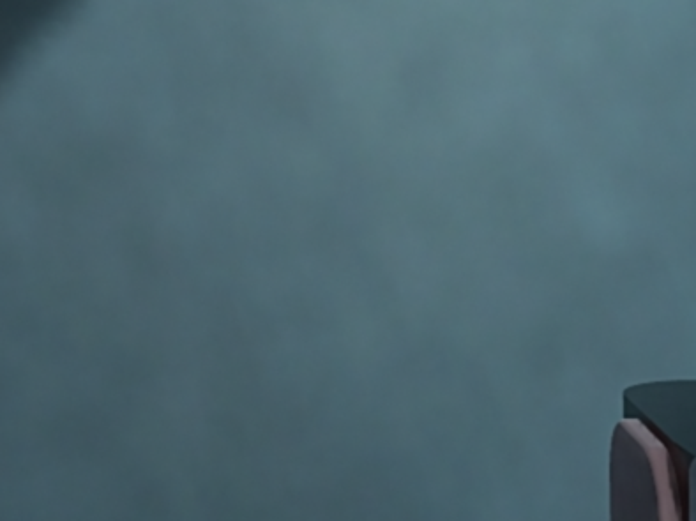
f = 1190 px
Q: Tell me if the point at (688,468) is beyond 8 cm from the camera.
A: yes
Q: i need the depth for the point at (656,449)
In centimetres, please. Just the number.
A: 13.9
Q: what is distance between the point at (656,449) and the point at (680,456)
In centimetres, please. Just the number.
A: 0.6
